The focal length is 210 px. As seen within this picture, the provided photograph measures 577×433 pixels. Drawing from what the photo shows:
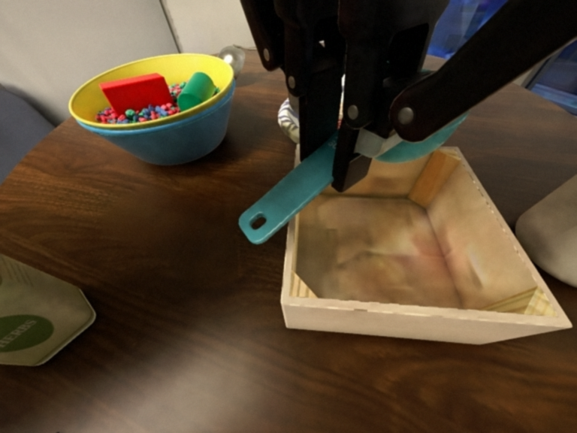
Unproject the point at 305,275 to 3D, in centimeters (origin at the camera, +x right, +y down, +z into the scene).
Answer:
(1.4, 4.7, 17.3)

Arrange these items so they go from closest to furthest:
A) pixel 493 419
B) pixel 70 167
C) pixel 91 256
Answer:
pixel 493 419, pixel 91 256, pixel 70 167

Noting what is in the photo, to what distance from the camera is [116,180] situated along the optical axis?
0.846 feet

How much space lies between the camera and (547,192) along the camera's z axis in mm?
220

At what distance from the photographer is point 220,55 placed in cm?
37.3

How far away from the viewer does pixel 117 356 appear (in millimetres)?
148

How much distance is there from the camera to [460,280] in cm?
15.9

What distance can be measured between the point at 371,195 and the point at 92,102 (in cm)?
33.3

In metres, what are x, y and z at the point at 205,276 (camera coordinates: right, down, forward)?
(-0.070, 0.050, 0.181)

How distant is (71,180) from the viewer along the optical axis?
261mm

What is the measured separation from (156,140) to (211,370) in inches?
8.12

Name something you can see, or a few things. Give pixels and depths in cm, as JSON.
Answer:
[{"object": "turquoise scoop", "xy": [274, 202], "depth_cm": 11.2}, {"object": "blue bowl", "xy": [173, 136], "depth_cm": 21.4}, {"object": "red block", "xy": [152, 86], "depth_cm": 23.0}]

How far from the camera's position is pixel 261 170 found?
0.849 feet

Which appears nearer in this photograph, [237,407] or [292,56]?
[292,56]

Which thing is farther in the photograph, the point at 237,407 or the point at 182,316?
the point at 182,316

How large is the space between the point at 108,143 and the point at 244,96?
221 millimetres

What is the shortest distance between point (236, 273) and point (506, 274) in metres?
0.179

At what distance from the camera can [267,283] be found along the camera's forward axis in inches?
6.87
